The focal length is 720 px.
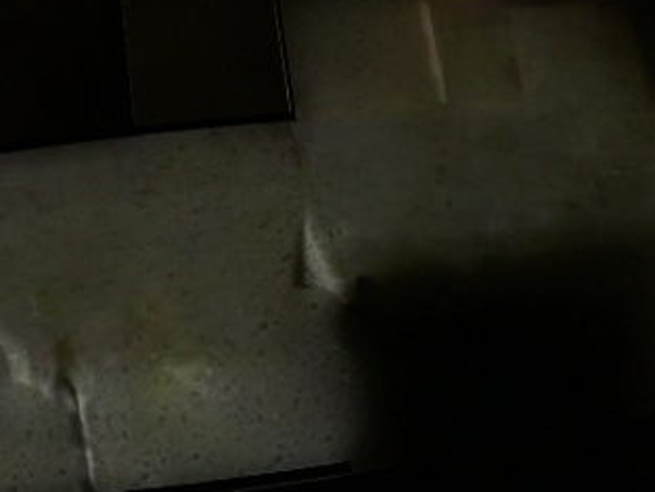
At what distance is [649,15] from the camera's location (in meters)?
1.415

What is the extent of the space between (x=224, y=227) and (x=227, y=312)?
14.1cm

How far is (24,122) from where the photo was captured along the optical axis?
1.115m

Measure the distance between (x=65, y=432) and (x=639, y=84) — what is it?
4.241 feet

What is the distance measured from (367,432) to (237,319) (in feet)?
0.970

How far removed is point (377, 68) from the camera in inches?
49.45

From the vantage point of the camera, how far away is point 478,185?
1.280 m

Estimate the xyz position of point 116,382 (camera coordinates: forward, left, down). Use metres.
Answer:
(1.109, 0.341, 0.220)

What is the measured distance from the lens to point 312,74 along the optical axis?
4.029ft

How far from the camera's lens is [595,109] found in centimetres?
135.5

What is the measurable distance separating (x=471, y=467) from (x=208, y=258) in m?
0.603

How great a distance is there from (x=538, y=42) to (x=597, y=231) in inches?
14.89

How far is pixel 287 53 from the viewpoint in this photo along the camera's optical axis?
1.221 m

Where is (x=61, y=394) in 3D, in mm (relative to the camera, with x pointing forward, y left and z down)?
(1087, 429, 240)

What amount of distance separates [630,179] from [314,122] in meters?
0.651

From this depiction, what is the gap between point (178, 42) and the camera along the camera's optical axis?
3.898 ft

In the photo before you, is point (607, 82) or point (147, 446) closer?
point (147, 446)

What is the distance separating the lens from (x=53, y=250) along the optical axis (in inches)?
43.48

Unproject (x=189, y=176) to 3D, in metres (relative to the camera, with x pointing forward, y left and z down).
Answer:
(1.165, 0.226, -0.115)
